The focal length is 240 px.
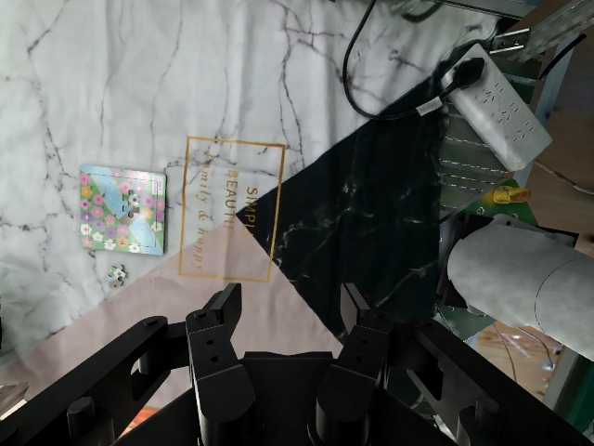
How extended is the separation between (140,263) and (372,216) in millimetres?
445

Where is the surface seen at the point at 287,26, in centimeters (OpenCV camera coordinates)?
(-1.6, -32.2, 38.7)

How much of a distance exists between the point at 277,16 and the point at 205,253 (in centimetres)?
42.3

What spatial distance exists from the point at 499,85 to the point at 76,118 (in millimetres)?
707

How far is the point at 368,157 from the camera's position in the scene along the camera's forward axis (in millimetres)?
422

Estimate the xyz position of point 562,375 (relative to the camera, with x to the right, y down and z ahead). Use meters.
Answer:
(0.634, 0.364, 0.562)

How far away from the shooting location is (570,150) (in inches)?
46.06

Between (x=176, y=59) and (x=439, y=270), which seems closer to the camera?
(x=176, y=59)

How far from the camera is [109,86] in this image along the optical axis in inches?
15.57

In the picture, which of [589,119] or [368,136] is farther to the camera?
[589,119]

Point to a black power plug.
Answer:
[468, 66]

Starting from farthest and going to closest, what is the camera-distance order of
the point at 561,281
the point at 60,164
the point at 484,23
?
the point at 60,164 → the point at 484,23 → the point at 561,281

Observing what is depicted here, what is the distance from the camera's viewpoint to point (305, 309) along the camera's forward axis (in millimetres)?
464

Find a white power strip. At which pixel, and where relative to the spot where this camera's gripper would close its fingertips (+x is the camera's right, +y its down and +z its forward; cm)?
(504, 122), offset (34.7, -21.4, 24.0)

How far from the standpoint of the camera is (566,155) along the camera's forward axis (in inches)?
46.20

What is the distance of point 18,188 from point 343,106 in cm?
59.5

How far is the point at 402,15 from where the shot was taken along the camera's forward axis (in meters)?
0.380

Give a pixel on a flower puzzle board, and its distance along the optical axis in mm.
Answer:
(161, 233), 431 mm

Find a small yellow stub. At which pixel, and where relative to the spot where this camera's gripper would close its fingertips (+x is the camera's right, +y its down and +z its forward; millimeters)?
[507,193], offset (359, -97, 248)

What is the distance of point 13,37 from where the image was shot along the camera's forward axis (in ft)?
1.260

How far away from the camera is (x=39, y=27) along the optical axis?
38.4 centimetres
